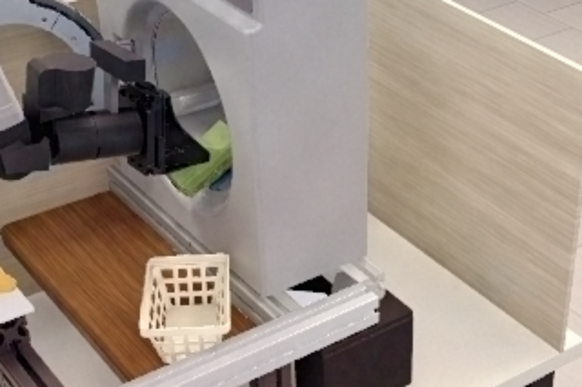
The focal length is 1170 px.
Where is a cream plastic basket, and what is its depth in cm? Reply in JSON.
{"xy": [184, 324], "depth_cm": 142.8}
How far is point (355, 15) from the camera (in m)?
1.284
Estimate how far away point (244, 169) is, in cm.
132.6
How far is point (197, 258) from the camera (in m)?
1.440
